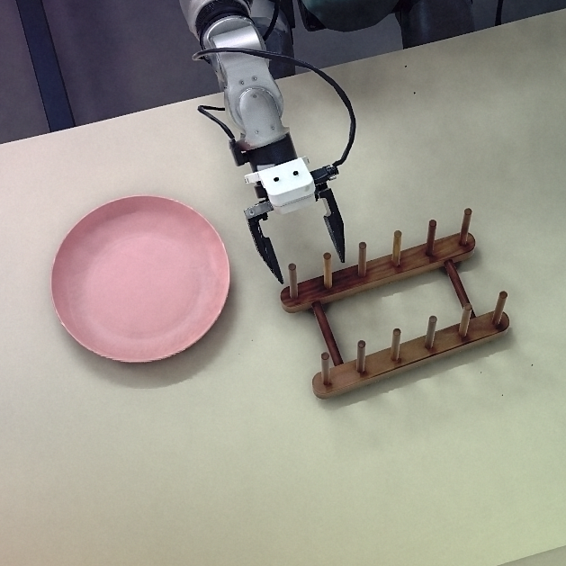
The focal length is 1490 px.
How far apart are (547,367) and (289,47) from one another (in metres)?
0.552

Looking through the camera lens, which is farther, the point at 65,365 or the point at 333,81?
the point at 65,365

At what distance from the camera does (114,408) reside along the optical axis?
5.083 ft

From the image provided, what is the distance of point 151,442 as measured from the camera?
5.033ft

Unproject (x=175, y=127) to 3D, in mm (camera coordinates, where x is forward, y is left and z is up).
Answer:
(1671, 121, 174)

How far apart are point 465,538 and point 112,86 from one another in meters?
1.343

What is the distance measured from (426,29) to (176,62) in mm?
842

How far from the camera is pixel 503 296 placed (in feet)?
4.844

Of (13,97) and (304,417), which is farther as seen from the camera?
(13,97)

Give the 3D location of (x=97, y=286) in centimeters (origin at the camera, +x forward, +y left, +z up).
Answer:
(159.6, 19.8, -0.4)

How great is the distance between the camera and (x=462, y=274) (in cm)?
159.1

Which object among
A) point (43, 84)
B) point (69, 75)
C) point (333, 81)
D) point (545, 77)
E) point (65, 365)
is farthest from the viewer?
point (69, 75)

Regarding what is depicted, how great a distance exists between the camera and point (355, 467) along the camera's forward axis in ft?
4.973

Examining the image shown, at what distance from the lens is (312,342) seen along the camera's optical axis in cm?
156.8

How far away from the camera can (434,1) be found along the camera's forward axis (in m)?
1.831

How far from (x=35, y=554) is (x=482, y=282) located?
543 mm

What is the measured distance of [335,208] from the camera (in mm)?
1534
